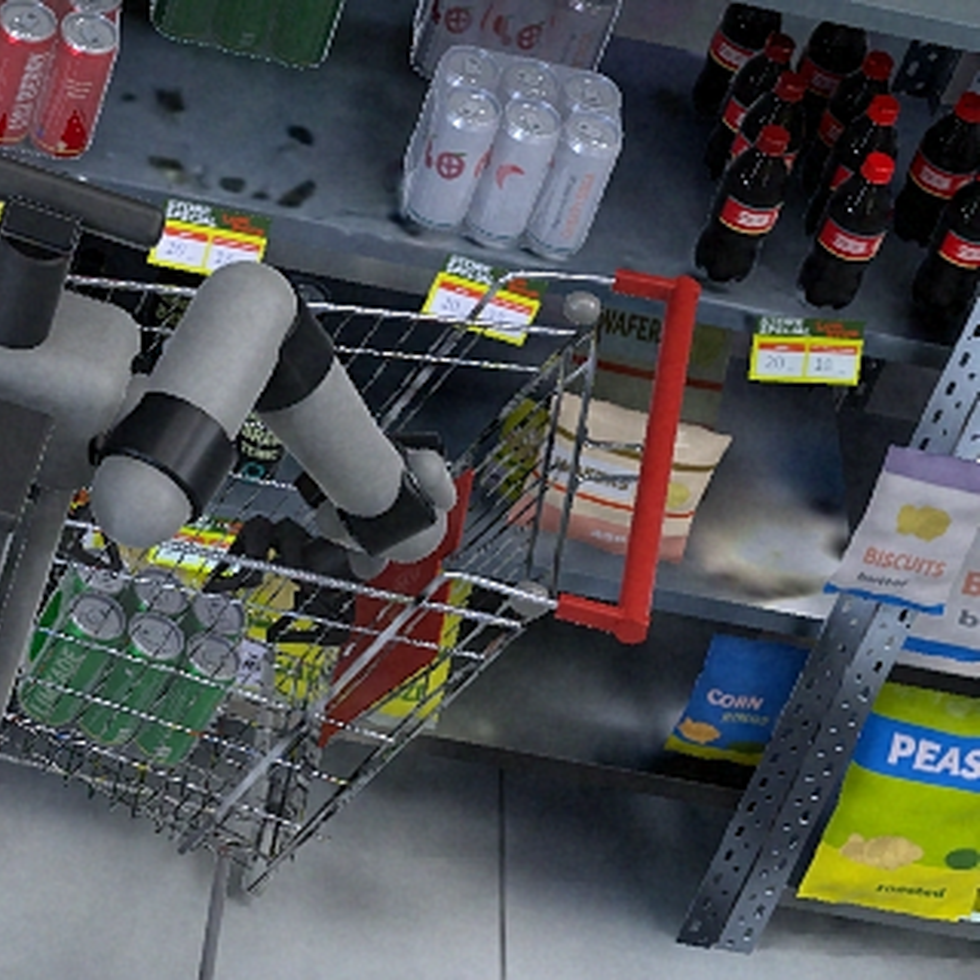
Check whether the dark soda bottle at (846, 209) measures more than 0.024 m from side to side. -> Yes.
